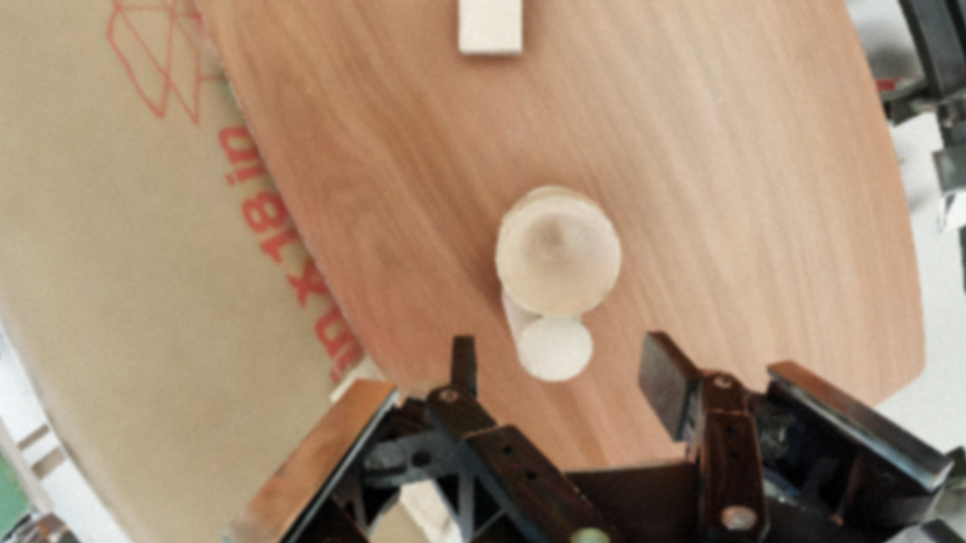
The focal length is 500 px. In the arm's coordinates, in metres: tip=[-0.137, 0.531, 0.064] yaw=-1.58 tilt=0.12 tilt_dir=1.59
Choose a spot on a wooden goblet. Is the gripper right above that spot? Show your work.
Wooden goblet: at (541, 230)
Going straight down, the gripper lands at: (553, 318)
Offset right in the picture ~ -0.005 m
Offset up in the picture ~ 0.033 m
Picture right, in the arm's axes = (cos(yaw), sin(yaw)) = (cos(-1.58), sin(-1.58)) = (-0.009, -1.000)
Picture up, in the arm's axes = (-sin(yaw), cos(yaw)) = (1.000, -0.009)
Move = offset right * picture right + offset up * picture up = -0.005 * (-0.009, -1.000) + 0.033 * (1.000, -0.009) = (0.033, 0.005) m
Target = tip + move = (-0.137, 0.531) + (0.033, 0.005) = (-0.104, 0.536) m
Length of the move = sqrt(0.033**2 + 0.005**2) = 0.033 m
Lined up (within 0.02 m)? 0.033 >= 0.02, so no
